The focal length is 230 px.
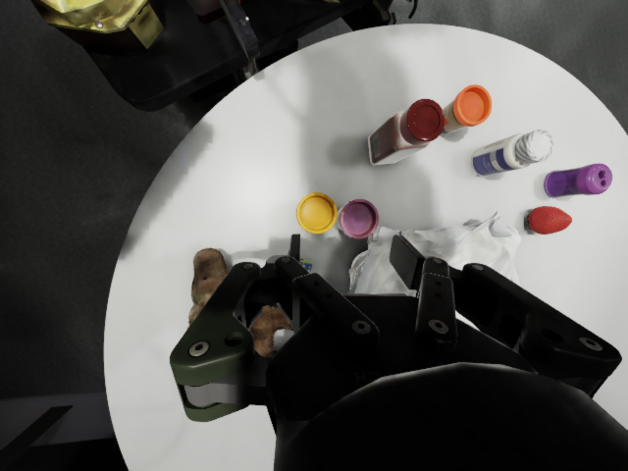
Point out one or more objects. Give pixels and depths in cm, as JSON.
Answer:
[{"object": "purple pencil sharpener", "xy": [566, 182], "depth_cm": 36.0}, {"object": "dark red spice jar", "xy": [384, 150], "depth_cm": 29.3}, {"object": "white bottle", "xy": [497, 155], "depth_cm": 32.2}]

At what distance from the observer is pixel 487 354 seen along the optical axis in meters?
0.073

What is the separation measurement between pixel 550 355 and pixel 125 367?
0.436 m

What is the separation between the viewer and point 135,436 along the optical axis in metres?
0.324

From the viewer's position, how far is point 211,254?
0.281 metres

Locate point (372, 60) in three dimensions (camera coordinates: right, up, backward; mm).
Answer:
(84, 253, -333)

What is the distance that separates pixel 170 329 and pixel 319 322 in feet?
1.070

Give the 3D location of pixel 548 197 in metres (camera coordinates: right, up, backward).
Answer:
(0.400, 0.065, -0.394)

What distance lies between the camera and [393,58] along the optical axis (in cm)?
33.7

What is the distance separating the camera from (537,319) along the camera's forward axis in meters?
0.085

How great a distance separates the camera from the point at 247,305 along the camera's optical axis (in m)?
0.115

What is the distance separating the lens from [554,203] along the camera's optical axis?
0.397m

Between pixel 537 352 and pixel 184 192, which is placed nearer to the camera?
pixel 537 352

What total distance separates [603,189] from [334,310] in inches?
19.62

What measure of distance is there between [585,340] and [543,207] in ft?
1.332

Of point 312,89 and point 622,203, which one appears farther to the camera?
point 622,203

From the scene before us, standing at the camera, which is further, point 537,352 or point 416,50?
point 416,50

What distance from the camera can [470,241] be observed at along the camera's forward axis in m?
0.336
